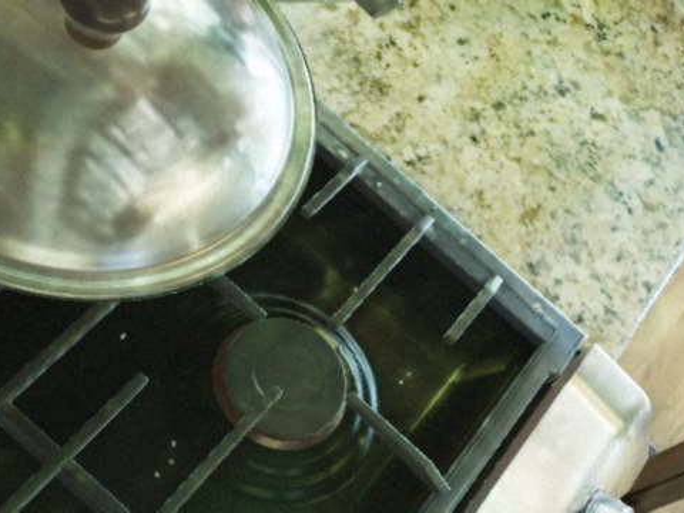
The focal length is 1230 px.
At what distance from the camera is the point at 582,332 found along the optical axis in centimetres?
79.8

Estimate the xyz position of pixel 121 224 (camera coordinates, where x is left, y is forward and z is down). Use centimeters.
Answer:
(10.8, 60.3, -1.6)

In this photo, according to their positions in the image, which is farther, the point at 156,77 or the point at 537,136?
the point at 537,136

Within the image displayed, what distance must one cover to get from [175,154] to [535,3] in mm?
439

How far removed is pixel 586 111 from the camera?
927mm

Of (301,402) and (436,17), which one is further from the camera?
(436,17)

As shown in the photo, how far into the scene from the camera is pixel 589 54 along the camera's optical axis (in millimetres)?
957

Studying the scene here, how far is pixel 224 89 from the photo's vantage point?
0.652 metres

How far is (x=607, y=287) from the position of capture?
855 millimetres

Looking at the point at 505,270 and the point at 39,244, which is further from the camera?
the point at 505,270

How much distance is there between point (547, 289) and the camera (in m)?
0.835

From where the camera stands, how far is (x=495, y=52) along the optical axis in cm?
92.1

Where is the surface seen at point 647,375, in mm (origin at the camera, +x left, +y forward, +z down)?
(-502, 2012, 195)

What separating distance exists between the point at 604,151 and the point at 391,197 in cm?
20.8

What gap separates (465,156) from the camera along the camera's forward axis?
33.96 inches

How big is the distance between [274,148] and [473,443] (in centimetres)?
21.4

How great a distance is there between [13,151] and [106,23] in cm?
7.5
